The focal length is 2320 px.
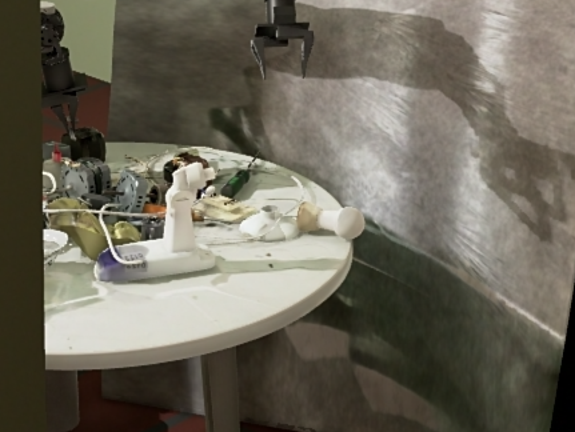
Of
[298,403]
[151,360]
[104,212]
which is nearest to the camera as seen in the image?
[151,360]

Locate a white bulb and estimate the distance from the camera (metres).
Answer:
[307,218], 4.341 metres

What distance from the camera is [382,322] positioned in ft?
16.129

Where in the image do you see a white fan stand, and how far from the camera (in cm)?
(180, 195), 416.0 cm

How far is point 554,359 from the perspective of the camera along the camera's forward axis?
4792 millimetres

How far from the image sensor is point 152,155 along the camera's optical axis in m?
4.723

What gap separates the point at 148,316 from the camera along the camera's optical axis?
4047mm

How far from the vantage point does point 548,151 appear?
4.666 m

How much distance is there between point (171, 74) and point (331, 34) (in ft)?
1.229

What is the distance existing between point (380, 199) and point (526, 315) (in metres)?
0.384

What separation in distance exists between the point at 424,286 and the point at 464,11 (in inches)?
23.59

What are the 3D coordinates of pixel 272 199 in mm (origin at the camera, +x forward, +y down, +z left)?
(4515, -32, 29)

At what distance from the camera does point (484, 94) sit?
4.672m

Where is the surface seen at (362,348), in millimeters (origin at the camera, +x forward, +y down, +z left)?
(4959, 284, -160)

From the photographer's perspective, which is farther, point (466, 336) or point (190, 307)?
point (466, 336)

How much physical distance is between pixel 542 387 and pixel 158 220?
3.205 feet

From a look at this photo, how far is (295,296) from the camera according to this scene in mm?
4118

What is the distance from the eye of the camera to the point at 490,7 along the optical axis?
181.63 inches

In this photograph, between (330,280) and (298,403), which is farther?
(298,403)
